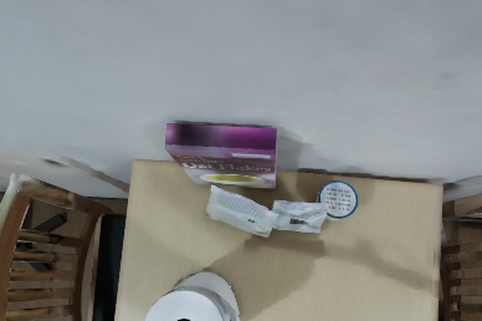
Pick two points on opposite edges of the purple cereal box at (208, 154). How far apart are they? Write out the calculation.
Real size ~ 19.0 cm
Edge pixels: (167, 152), (275, 158)
Size in the image = sqrt((275 - 167)**2 + (158 - 152)**2) = 108 px
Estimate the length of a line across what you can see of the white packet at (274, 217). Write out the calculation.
Real size ~ 25.6 cm
Edge pixels: (207, 207), (321, 224)
Size in the image = sqrt((321 - 207)**2 + (224 - 207)**2) = 115 px
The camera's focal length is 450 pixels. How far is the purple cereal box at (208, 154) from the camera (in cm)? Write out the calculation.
Distance from the camera = focal length * real size / size in the image = 450 * 19.0 / 108 = 79.2 cm
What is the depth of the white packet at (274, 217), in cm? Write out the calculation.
Distance from the camera = focal length * real size / size in the image = 450 * 25.6 / 115 = 100.2 cm
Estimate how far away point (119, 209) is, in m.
1.82
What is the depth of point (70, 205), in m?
1.18
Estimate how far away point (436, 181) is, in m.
1.18
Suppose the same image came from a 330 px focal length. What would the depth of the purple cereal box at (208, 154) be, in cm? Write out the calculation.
Distance from the camera = focal length * real size / size in the image = 330 * 19.0 / 108 = 58.1 cm
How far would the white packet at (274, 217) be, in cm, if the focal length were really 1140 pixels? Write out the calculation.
Distance from the camera = focal length * real size / size in the image = 1140 * 25.6 / 115 = 253.8 cm
